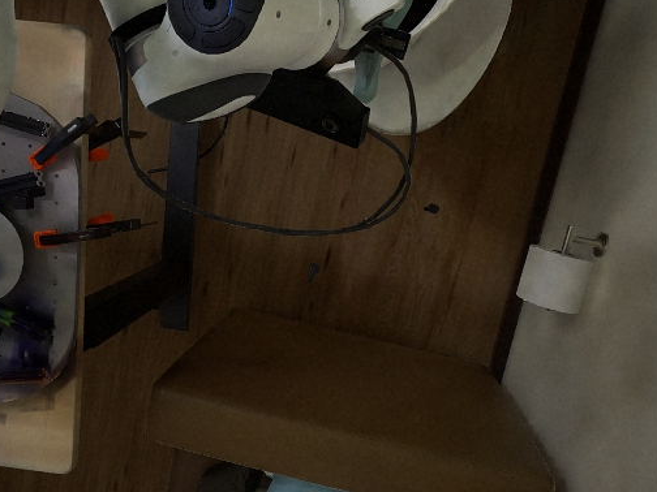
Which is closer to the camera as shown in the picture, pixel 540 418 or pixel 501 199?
pixel 540 418

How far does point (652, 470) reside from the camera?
811 millimetres

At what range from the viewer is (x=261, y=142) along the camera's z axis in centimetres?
163.6

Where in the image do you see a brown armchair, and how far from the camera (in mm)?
[292, 388], 1131 mm

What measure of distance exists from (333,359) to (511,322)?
53.8 cm

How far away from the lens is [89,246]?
5.600 ft

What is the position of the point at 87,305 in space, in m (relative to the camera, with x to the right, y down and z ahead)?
(-0.436, 0.108, 1.065)

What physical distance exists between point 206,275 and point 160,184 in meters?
0.290

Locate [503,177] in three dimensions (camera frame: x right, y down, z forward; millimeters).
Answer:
(474, -185, 1606)

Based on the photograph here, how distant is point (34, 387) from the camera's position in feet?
2.933

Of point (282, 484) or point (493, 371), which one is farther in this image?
point (493, 371)

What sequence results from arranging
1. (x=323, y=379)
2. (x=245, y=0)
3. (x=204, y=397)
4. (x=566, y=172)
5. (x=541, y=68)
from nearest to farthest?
(x=245, y=0), (x=204, y=397), (x=323, y=379), (x=566, y=172), (x=541, y=68)

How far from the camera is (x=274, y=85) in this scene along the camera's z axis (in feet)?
1.918

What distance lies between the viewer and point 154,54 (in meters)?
0.457

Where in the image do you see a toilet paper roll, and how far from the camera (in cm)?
(540, 280), 111.5 cm

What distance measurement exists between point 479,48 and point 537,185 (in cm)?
57.5

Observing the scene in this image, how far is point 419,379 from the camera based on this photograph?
1347 mm

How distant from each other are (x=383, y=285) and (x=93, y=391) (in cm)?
92.5

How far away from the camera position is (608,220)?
113.3 cm
